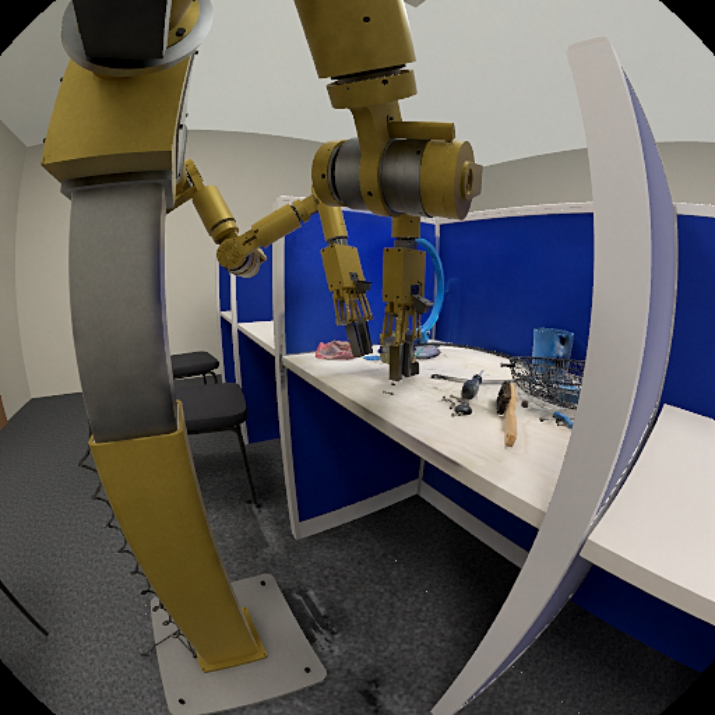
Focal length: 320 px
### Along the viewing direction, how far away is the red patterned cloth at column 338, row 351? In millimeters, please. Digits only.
912

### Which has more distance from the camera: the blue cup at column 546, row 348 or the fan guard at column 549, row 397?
blue cup

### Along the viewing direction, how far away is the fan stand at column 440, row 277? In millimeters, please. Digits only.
1014

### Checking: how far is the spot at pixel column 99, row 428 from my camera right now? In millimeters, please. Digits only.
356

